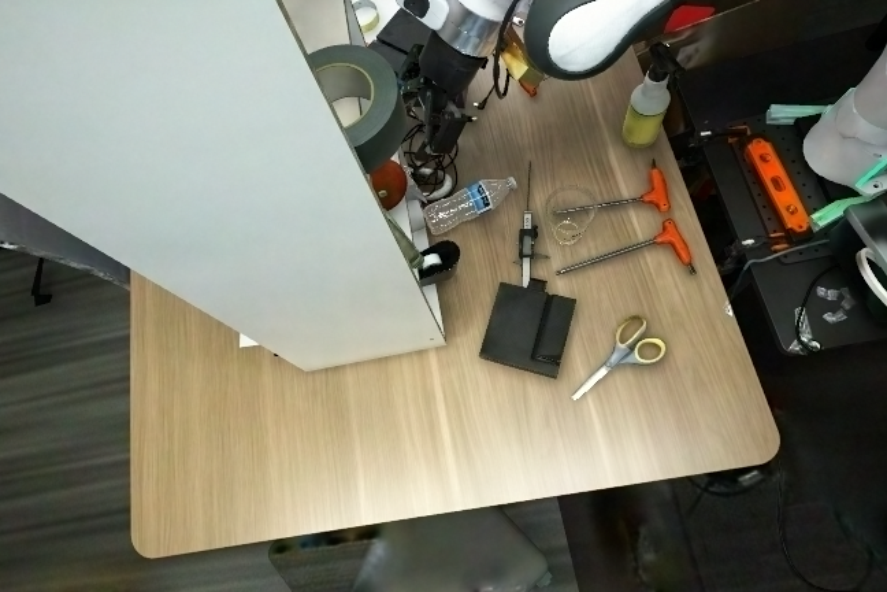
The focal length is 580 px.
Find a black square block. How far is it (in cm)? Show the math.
Position in the image: (531, 346)
Edges: (517, 368), (541, 279)
Apparent size = √((541 - 517)² + (368 - 279)²) = 92 px
Physical size ≈ 18.5 cm
Depth = focal length × physical size / apparent size = 580 × 18.5 / 92 = 116.6 cm
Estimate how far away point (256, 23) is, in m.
0.367
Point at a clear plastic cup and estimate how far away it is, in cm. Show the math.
Position in the image: (575, 211)
Edges: (563, 185), (581, 236)
Apparent size = √((581 - 563)² + (236 - 185)²) = 54 px
Physical size ≈ 10.5 cm
Depth = focal length × physical size / apparent size = 580 × 10.5 / 54 = 112.8 cm
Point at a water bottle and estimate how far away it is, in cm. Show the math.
Position in the image: (493, 189)
Edges: (427, 222), (511, 183)
Apparent size = √((511 - 427)² + (222 - 183)²) = 93 px
Physical size ≈ 18.9 cm
Depth = focal length × physical size / apparent size = 580 × 18.9 / 93 = 117.9 cm
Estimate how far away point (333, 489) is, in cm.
109.5
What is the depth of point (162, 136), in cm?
45.3
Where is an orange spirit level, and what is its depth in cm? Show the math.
Position in the image: (775, 174)
Edges: (749, 134), (803, 242)
Apparent size = √((803 - 749)² + (242 - 134)²) = 121 px
Physical size ≈ 22.7 cm
Depth = focal length × physical size / apparent size = 580 × 22.7 / 121 = 108.8 cm
